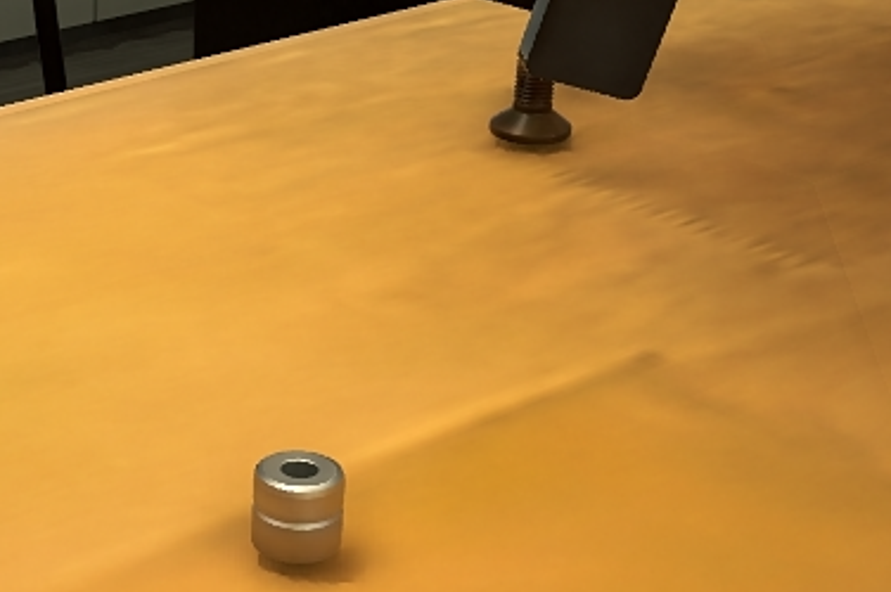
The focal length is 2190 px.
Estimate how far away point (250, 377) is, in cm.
31.4
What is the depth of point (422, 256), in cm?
35.6
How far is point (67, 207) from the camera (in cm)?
37.3
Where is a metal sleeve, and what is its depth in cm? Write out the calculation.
Pixel: (302, 517)
Edges: (294, 563), (301, 450)
Apparent size = √((301 − 294)² + (563 − 450)²) = 113 px
Physical size ≈ 1.4 cm
Distance from the camera = focal length × physical size / apparent size = 2190 × 1.4 / 113 = 27.1 cm
